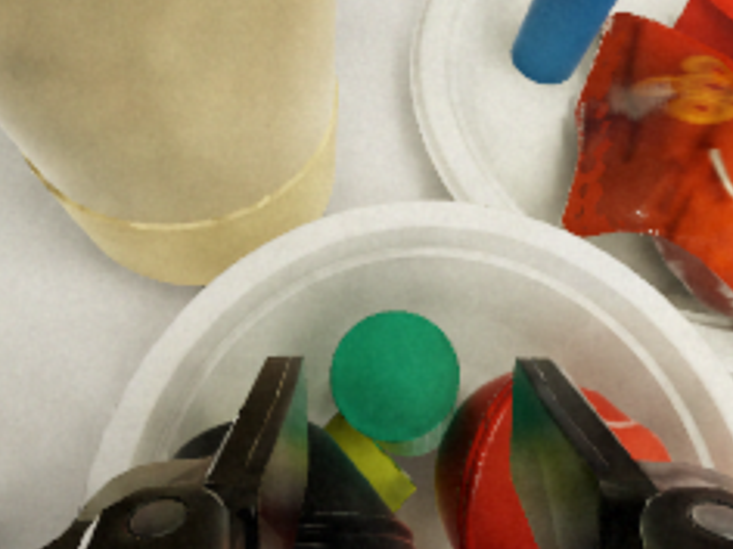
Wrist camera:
I want to know how far the green cylinder block at pixel <392, 348> is from the camera. Use a full sentence.
The green cylinder block at pixel <392, 348> has a depth from the camera of 137 mm.
I want to know how far the red chips bag at pixel <660, 113> is from the camera. Use a full sentence.
The red chips bag at pixel <660, 113> has a depth from the camera of 197 mm.
I want to know how far pixel <358, 352> is from the camera. Use a full sentence.
Pixel <358, 352> has a depth from the camera of 138 mm.
I want to know how far pixel <166, 339> is from the camera. Use a full sentence.
Pixel <166, 339> has a depth from the camera of 136 mm.
I want to know how far pixel <20, 237> is from the camera. Use a full sentence.
Pixel <20, 237> has a depth from the camera of 205 mm.
I want to know how far pixel <541, 200> is from the camera. Use a full sentence.
Pixel <541, 200> has a depth from the camera of 223 mm.
Estimate depth: pixel <520, 488>. Use a full sentence.
Looking through the camera, pixel <520, 488> is about 93 mm away.
What is the distance between pixel <35, 206> and the red chips bag at pixel <660, 113>, measured point to point? Reply in plain English.
Straight-line distance, pixel <35, 206> to the red chips bag at pixel <660, 113>: 222 mm.
